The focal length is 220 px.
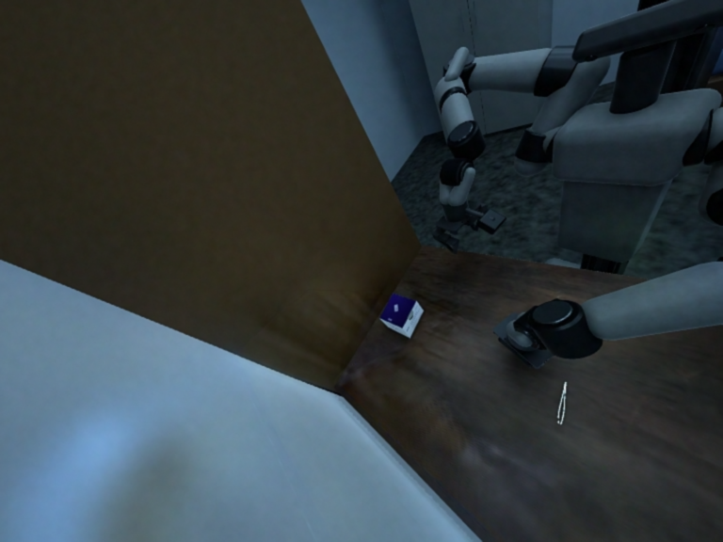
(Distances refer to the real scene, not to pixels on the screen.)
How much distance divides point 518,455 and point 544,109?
763mm

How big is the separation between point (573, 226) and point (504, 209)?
1.272m

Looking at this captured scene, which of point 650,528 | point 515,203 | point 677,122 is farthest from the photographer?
point 515,203

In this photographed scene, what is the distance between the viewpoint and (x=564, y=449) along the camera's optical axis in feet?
1.352

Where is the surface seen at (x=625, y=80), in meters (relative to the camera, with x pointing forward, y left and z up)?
(0.389, -0.463, 0.334)

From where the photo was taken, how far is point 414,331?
0.703m

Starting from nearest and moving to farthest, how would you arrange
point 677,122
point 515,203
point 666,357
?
point 677,122, point 666,357, point 515,203

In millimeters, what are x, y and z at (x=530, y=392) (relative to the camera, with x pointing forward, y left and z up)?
(482, -367, -265)

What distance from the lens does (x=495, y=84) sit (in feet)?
1.831

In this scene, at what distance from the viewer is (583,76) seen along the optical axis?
1.503 feet

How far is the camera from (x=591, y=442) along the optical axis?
40.1 centimetres

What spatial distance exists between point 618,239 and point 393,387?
0.713 metres

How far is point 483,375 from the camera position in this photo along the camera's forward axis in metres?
0.542

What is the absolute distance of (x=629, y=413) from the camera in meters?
0.399

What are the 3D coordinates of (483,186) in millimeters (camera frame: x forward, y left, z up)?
(2014, -1107, 765)

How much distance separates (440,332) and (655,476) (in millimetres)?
411

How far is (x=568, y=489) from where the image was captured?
1.259ft

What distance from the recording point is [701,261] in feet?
3.306

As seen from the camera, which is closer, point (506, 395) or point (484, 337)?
point (506, 395)

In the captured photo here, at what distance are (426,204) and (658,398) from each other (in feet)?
6.872

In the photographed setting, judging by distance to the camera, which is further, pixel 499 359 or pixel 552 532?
pixel 499 359

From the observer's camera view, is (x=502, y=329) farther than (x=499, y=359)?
No

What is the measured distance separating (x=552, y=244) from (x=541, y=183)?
622 millimetres
